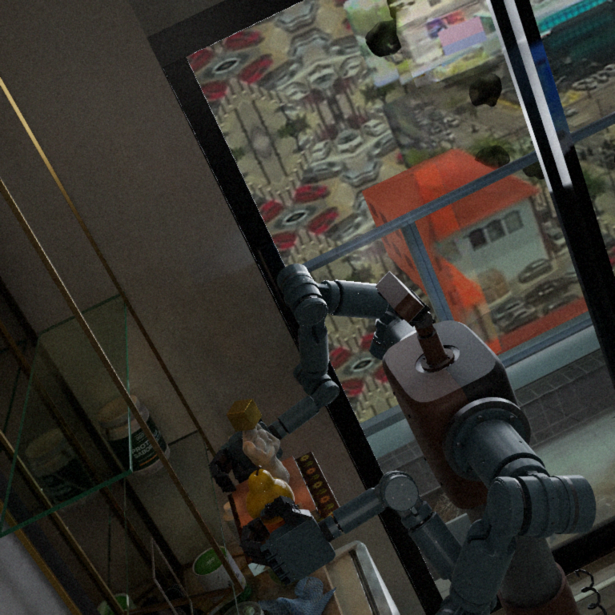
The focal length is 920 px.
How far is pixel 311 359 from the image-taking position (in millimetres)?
2065

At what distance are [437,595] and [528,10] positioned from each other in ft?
5.924

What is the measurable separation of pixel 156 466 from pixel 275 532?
71.3 cm

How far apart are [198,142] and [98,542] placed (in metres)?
0.960

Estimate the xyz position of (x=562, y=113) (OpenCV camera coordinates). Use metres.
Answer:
(0.661, -0.503, 2.388)

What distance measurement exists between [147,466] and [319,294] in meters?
0.689

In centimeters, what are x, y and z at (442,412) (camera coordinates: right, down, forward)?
(24.6, 19.1, 168.2)

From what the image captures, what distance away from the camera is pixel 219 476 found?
1985 millimetres

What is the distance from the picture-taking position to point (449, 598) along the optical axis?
1.629 meters

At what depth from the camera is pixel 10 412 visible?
1.856 m

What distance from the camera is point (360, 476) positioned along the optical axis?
2.676 meters

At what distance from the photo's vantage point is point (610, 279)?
259.4cm

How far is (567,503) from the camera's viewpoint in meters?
1.458

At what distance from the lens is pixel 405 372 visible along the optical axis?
1.812 meters

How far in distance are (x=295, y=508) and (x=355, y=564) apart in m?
0.849

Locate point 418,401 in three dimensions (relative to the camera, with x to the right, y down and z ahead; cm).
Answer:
(20.5, 17.4, 170.7)

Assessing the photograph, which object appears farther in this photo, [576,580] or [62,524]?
[576,580]

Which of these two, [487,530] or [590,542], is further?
[590,542]

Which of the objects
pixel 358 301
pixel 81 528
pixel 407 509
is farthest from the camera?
pixel 358 301

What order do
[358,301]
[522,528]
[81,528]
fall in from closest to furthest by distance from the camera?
[522,528]
[81,528]
[358,301]

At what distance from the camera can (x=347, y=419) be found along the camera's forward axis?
2.668 m

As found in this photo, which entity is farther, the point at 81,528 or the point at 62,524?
the point at 81,528

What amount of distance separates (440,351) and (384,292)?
0.538ft
